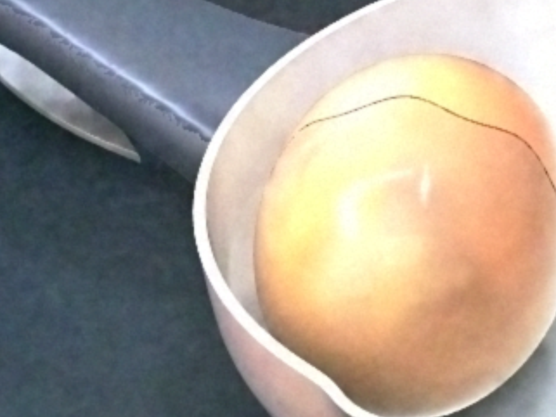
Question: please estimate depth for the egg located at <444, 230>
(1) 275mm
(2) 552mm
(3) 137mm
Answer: 1

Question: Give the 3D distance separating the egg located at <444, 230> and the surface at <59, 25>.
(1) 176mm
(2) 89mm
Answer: 2

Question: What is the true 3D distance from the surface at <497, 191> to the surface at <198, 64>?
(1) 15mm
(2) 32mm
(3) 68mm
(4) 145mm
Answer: 3

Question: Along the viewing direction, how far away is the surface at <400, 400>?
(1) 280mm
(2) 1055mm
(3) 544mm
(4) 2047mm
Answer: 1

